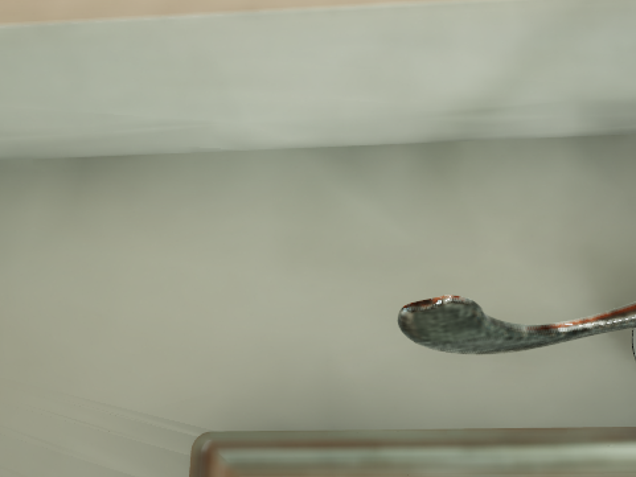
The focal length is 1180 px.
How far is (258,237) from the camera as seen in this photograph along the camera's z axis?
49.0cm

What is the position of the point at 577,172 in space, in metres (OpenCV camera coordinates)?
(0.106, -0.027, 0.478)

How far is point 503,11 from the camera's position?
40.0 centimetres

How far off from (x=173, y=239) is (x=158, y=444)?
86 mm

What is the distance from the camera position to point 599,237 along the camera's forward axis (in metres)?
0.466

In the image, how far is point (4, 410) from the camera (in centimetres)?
48.0

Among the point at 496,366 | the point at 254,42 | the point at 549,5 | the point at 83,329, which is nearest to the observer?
the point at 549,5

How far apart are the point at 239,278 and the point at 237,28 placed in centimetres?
11.3

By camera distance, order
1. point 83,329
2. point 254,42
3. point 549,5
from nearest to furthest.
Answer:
1. point 549,5
2. point 254,42
3. point 83,329

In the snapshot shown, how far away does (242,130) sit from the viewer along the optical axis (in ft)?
1.605

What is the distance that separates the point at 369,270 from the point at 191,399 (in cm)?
8.7

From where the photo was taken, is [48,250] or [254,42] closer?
[254,42]

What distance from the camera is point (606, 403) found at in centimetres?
44.1

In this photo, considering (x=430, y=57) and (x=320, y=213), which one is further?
(x=320, y=213)

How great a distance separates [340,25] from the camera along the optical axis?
1.352 feet

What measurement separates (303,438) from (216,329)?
0.059 m

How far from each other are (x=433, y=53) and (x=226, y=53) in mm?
75

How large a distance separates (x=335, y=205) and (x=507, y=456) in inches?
4.95

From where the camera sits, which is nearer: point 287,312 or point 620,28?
point 620,28

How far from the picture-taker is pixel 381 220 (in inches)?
19.06

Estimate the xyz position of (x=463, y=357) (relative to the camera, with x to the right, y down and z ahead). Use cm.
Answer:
(5.7, 4.6, 45.7)

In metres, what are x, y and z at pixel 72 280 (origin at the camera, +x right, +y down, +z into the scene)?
(-0.102, 0.018, 0.497)

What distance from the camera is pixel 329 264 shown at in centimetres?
48.1
